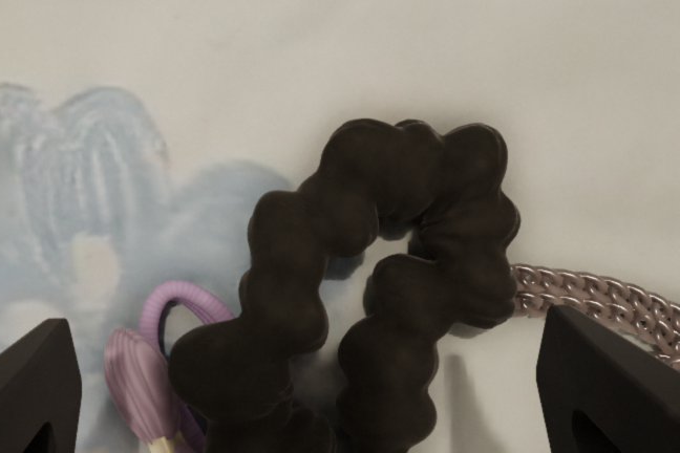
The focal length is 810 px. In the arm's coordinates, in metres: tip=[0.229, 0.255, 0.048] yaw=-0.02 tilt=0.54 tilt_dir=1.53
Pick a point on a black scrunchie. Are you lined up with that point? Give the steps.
Black scrunchie: at (378, 371)
Where the gripper would land: (301, 311)
Error right in the image ≈ 0.015 m
Error up in the image ≈ -0.014 m
Image right, in the arm's axes = (cos(yaw), sin(yaw)) = (cos(-0.02), sin(-0.02)) = (1.000, -0.020)
Image up, in the arm's axes = (-sin(yaw), cos(yaw)) = (0.020, 1.000)
Move = error right × image right + error up × image up = 0.015 × (1.000, -0.020) + (-0.014) × (0.020, 1.000) = (0.015, -0.014) m
Goal = tip + move = (0.229, 0.255) + (0.015, -0.014) = (0.244, 0.241) m
Distance to move = √(0.015² + (-0.014)²) = 0.021 m
Lined up (within 0.02 m)? 0.021 ≥ 0.02, so no
